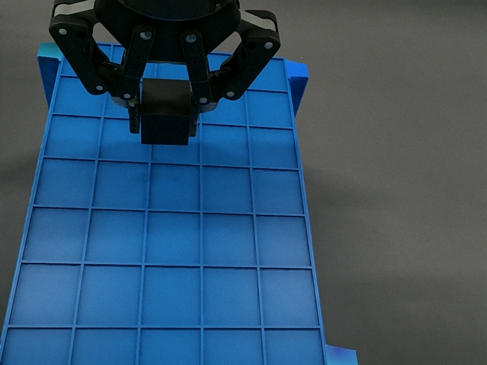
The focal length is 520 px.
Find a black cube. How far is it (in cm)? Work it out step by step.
Location: (160, 112)
Endpoints: (164, 144), (166, 78)
Apparent size = sqrt((166 - 164)^2 + (144 - 78)^2) = 66 px
Physical size: about 4.9 cm
Depth = focal length * physical size / apparent size = 520 * 4.9 / 66 = 38.6 cm
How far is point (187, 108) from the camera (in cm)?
37.3
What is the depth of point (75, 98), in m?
0.443
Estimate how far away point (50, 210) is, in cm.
37.9
